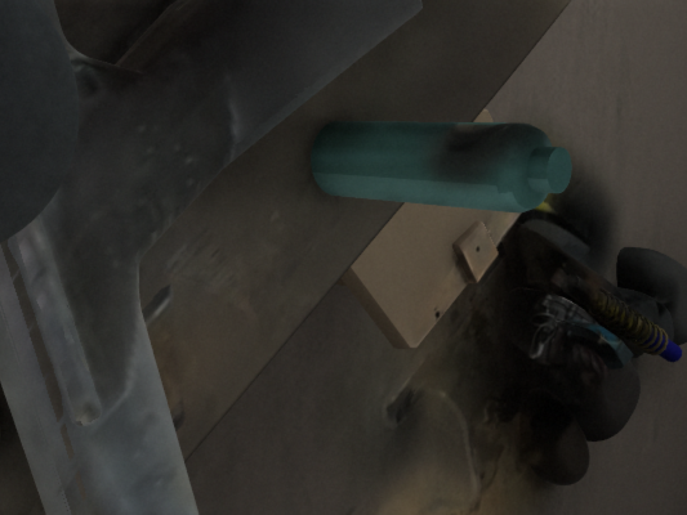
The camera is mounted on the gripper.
Tell me the distance from the viewpoint to the spot at (344, 224).
A. 83.1 centimeters
B. 24.0 centimeters
C. 44.7 centimeters
C
Range to the spot at (397, 389)?
A. 327.8 centimeters
B. 73.6 centimeters
C. 155.3 centimeters
C
How much more distant than the spot at (36, 197) is the spot at (248, 295)?
A. 37.8 centimeters
B. 22.1 centimeters
C. 12.9 centimeters
B
what's the real distance the spot at (375, 94) to the spot at (579, 250)
A. 91.6 centimeters
B. 158.7 centimeters
B
From where this photo was taken, how far away is the spot at (579, 250)?
A. 104.2 centimeters
B. 196.3 centimeters
B
Which object lies further away from the lens, the spot at (375, 94) or the spot at (612, 98)?
A. the spot at (375, 94)
B. the spot at (612, 98)
B
